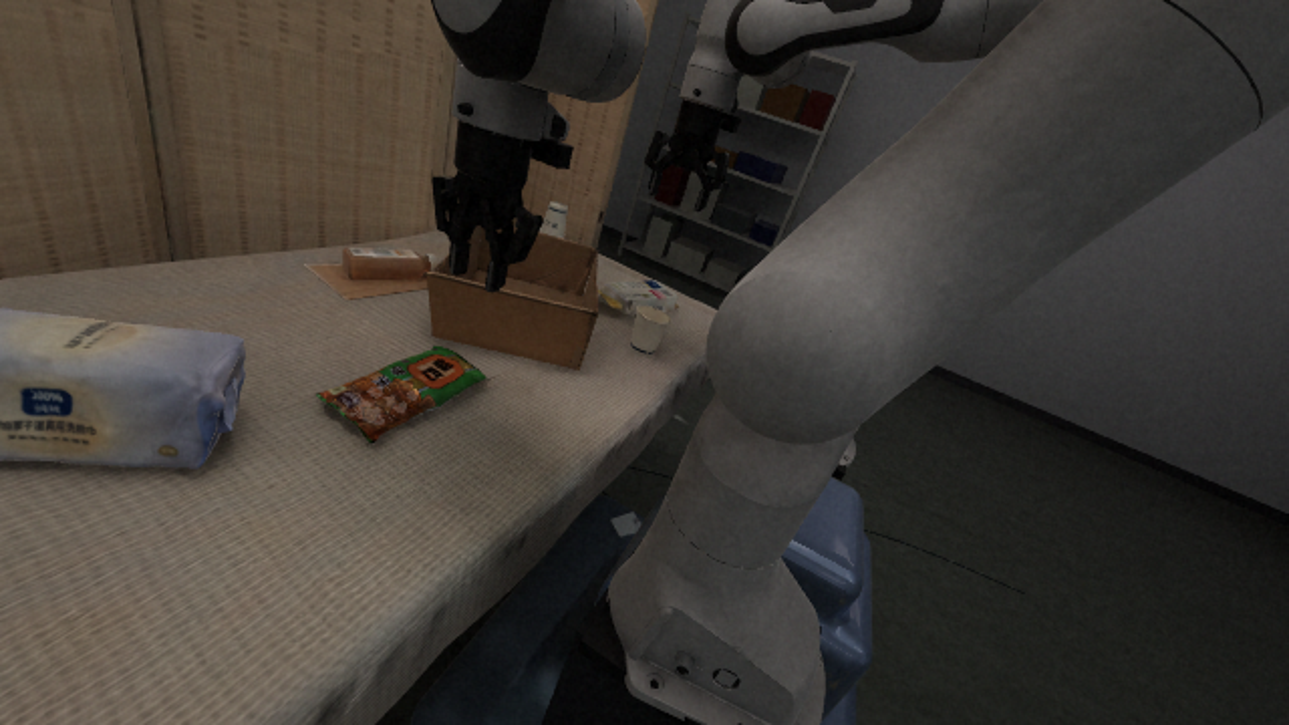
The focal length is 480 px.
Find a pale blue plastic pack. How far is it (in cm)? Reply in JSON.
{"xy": [141, 387], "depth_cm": 42.7}
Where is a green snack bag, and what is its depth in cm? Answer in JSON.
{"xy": [389, 391], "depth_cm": 61.2}
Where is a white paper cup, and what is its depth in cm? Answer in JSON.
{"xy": [655, 329], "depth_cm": 93.5}
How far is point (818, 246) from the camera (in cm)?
24.8
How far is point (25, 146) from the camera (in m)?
0.666
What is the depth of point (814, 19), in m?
0.611
